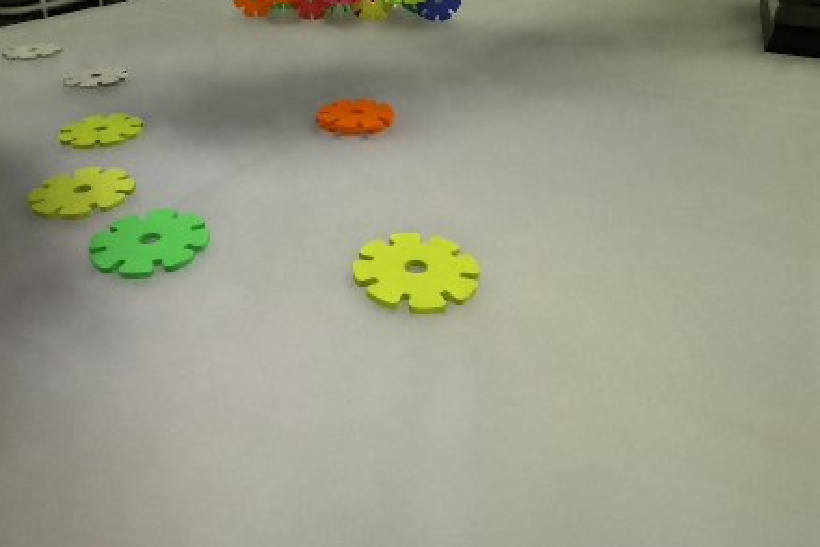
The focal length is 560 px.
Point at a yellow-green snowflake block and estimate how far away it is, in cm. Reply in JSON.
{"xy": [95, 131], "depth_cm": 22.1}
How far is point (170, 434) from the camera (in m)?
0.102
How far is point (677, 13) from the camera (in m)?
0.422
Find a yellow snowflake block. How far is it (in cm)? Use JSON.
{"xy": [45, 205], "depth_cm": 17.0}
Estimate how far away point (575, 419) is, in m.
0.104
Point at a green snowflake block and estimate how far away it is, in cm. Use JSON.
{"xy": [127, 242], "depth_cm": 15.2}
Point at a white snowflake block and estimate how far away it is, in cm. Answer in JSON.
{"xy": [99, 79], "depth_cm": 28.0}
